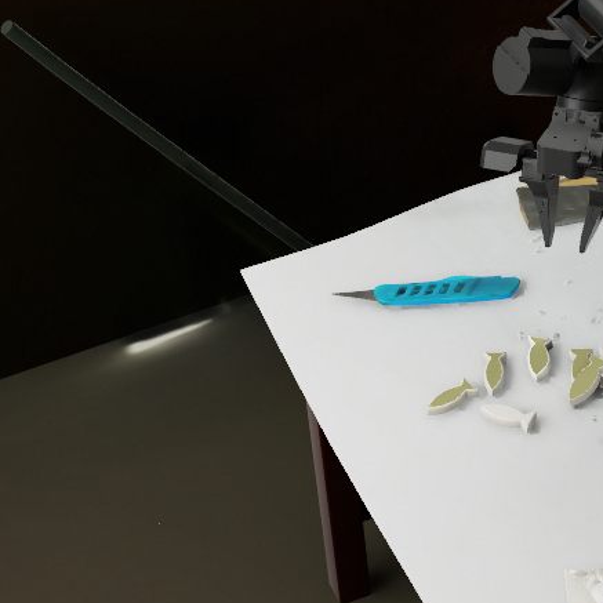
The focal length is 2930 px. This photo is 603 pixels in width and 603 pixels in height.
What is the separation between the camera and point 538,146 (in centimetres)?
288.1

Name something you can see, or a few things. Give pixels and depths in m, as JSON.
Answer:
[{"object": "blue utility knife", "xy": [387, 294], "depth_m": 3.090}]

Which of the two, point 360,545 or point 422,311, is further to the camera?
point 360,545

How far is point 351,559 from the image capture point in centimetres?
343.5

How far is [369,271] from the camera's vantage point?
3137 mm

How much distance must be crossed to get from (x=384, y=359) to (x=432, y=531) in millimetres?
245

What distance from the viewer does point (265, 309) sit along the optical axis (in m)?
3.11

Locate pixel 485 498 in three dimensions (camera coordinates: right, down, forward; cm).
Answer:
(18.1, 19.5, 288.9)

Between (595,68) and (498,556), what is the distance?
494 mm

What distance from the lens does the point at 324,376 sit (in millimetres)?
3030

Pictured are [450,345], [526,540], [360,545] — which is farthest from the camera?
[360,545]

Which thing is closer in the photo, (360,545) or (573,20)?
(573,20)

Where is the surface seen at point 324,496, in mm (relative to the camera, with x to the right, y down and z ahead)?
(27, 223, 3359)

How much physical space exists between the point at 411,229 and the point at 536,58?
1.211ft

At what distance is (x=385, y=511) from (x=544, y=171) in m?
0.37

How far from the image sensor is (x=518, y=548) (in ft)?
9.31

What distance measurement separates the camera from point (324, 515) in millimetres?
3397

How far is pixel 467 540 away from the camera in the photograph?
9.358 ft
